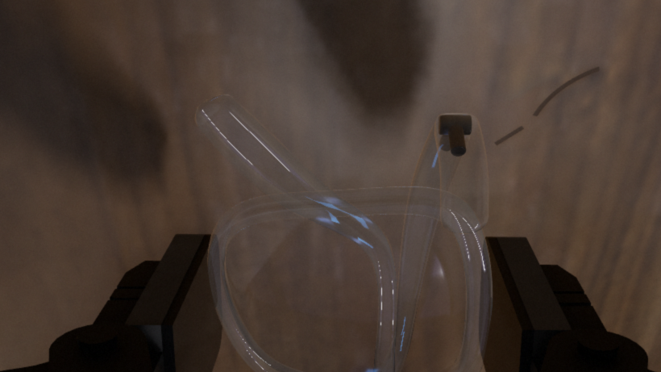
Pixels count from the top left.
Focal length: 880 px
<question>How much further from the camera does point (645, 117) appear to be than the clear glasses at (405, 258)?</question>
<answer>~5.3 centimetres</answer>
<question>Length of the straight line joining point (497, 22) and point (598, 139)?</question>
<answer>~4.4 centimetres</answer>
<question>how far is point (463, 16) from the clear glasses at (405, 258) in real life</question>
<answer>~5.0 centimetres</answer>
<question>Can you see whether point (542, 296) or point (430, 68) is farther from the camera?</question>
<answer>point (430, 68)</answer>
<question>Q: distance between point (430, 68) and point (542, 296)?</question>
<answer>~5.7 centimetres</answer>
